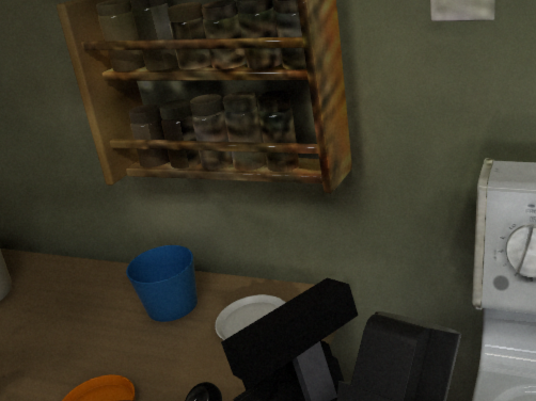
Prompt: Quick check: width of the blue cup at (172, 265) (cm)?
Response: 8.2 centimeters

Prompt: Tell me how far into the scene the blue cup at (172, 265) sits, measured from the camera. Use cm.
Response: 94.3 centimeters

